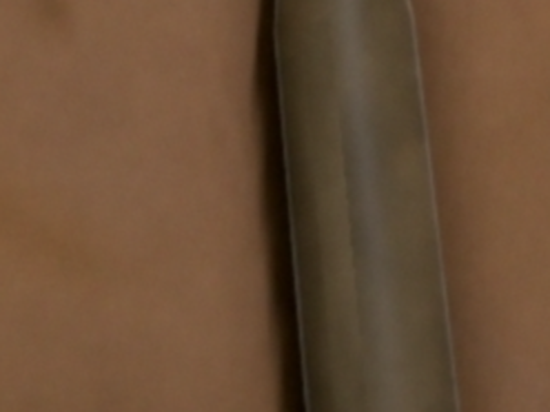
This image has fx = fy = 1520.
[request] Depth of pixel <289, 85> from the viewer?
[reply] 147 millimetres.
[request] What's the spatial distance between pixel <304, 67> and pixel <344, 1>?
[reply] 7 millimetres.
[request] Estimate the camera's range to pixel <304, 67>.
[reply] 145 millimetres.
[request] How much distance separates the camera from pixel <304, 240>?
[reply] 147 millimetres.
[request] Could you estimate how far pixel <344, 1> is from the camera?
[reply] 143 millimetres.
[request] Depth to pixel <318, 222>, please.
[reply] 145 millimetres.
